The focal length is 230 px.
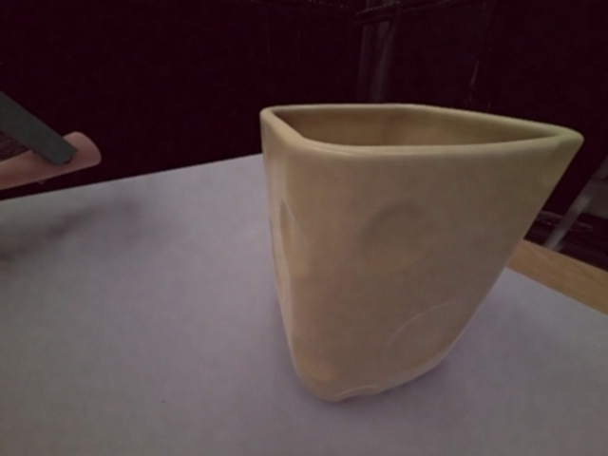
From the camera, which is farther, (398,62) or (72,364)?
(398,62)

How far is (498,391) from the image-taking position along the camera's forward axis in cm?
10.8

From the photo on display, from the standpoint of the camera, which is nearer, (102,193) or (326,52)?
(102,193)

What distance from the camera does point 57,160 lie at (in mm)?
198

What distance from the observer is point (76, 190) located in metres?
0.30

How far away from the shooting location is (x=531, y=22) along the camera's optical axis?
102.3 cm

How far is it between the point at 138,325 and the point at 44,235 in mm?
170

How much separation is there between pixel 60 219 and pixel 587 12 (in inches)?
57.66

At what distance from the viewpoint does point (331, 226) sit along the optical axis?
52mm

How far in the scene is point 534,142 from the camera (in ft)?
0.17

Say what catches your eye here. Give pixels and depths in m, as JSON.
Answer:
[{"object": "beige ceramic cup", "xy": [343, 181], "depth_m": 0.046}, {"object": "pink hairbrush", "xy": [27, 166], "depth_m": 0.186}]

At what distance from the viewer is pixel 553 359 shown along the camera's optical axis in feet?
0.39

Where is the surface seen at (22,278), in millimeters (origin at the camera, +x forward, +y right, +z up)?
(168, -204, -37)

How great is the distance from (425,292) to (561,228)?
4.934ft

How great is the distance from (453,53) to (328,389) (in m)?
1.49

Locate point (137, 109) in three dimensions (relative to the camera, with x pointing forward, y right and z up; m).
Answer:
(1.055, -0.757, 0.537)

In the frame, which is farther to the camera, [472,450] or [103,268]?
[103,268]

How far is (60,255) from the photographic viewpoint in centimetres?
19.0
